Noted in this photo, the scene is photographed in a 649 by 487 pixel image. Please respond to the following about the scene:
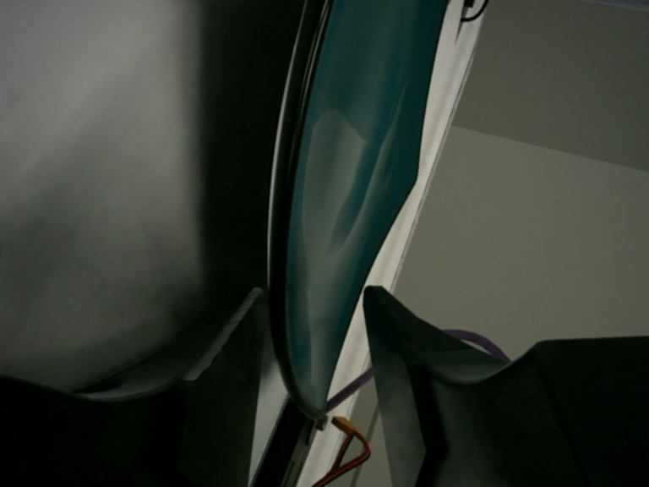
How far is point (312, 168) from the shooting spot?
0.447ft

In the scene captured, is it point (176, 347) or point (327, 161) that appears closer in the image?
point (176, 347)

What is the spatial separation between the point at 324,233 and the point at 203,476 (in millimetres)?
106

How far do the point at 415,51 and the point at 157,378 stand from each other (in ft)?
0.657

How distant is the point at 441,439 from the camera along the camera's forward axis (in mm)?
73

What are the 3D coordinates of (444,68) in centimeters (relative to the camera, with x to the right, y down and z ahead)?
(12.8, -18.5, 48.8)

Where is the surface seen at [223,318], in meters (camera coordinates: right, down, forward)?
(-0.026, 0.019, 0.116)

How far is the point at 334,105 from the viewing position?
0.139 meters

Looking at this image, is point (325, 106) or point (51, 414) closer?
point (51, 414)

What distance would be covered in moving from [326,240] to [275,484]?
0.140 metres

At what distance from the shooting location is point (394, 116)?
23.6 centimetres

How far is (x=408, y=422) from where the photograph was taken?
8.7 centimetres

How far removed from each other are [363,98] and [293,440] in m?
0.179

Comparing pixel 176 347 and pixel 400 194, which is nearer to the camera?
pixel 176 347

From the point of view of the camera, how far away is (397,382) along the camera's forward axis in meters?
0.095

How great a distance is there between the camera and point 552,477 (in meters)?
0.037

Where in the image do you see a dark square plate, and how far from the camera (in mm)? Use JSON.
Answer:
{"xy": [368, 155], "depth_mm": 211}

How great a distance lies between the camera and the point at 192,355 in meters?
0.092
